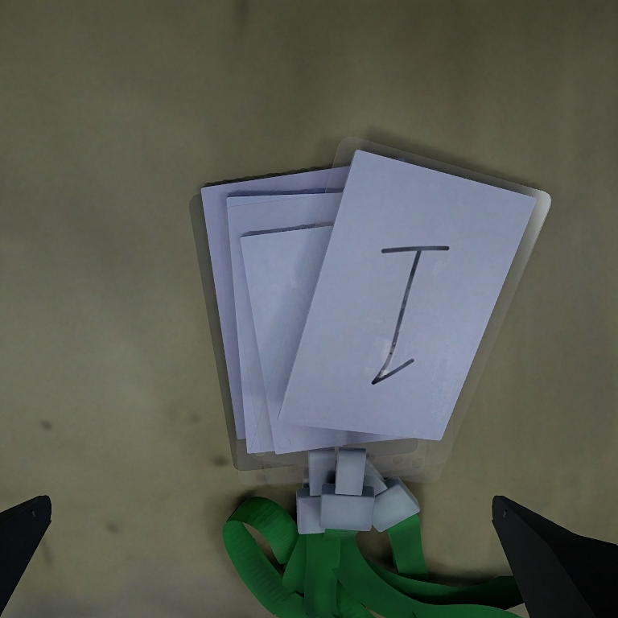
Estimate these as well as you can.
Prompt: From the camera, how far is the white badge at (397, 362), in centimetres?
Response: 22.3 cm.

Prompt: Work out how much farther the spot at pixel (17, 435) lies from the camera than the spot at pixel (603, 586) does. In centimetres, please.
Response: 14.6 cm.

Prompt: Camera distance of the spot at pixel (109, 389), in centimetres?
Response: 23.9 cm.

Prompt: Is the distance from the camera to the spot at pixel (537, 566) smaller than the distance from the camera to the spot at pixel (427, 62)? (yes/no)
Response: Yes.

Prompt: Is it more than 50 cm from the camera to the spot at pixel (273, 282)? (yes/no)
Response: No.

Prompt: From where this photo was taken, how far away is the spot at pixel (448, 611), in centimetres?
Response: 28.8 cm.

